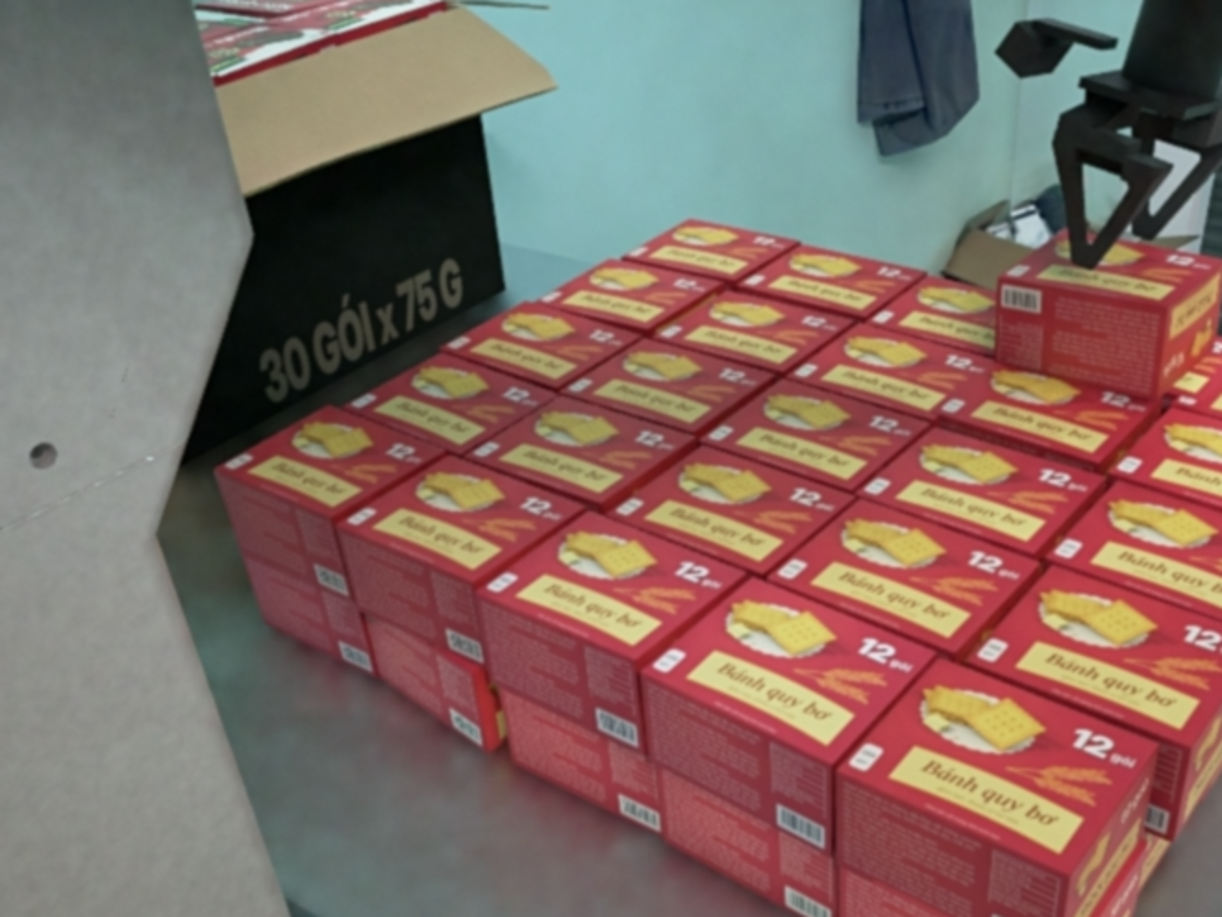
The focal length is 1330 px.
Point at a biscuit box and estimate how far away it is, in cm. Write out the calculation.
Location: (1097, 314)
Edges: (996, 292), (1216, 335)
Size in the image = sqrt((1216 - 996)^2 + (335 - 292)^2) = 224 px
Real size: about 14.4 cm
Depth = focal length * real size / size in the image = 1330 * 14.4 / 224 = 85.5 cm
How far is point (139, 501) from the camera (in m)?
0.40
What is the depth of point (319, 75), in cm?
100.4
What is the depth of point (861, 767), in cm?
57.5
